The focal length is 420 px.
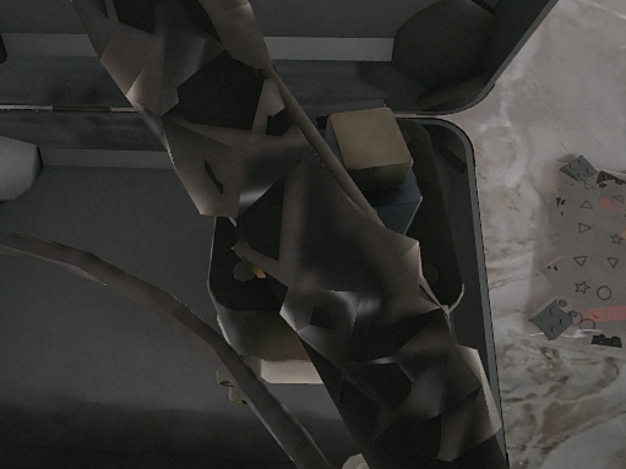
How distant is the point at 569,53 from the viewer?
34.2cm

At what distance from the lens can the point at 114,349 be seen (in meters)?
0.257

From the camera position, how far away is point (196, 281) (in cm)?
27.2

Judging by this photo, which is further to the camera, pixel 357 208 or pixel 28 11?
pixel 28 11

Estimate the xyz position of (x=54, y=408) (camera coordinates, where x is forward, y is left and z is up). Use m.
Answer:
(0.245, 0.158, -0.106)

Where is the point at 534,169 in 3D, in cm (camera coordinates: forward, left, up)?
(30.8, -15.7, 4.7)

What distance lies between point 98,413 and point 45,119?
18.7 cm

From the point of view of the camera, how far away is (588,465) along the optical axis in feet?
0.826

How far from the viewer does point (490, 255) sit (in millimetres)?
288

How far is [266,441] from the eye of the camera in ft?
0.803

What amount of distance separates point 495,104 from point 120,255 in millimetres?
297

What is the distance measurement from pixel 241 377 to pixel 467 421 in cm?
2.3

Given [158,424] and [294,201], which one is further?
[158,424]

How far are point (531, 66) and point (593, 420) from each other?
0.254 metres

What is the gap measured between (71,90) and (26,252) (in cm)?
24.5

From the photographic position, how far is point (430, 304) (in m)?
0.029

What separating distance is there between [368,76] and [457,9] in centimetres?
5.8

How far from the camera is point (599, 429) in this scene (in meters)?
0.258

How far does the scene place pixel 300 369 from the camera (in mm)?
74

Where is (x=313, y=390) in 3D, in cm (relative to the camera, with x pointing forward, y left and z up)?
(25.5, 0.1, -9.4)

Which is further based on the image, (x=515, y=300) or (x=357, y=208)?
(x=515, y=300)
